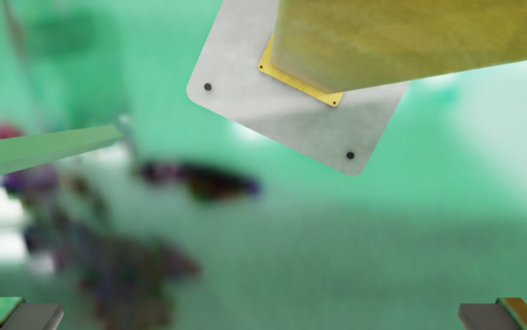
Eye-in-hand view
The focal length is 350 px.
Shift needed to aim at the spot at pixel (340, 34), excluding any forward motion, in m?
=> 0.066 m right, 0.040 m up
does the gripper need to shift right to line up with the spot at pixel (381, 28)
=> yes
Robot, is the spot at pixel (518, 31) under 0.08 m from your finger tips?
=> no
Estimate how much forward motion is left before the fingertips draw level with the spot at pixel (340, 34). [m]
=> 0.255 m
if the hand moves 0.3 m straight ahead, does it still fall short of the spot at pixel (381, 28)
=> no
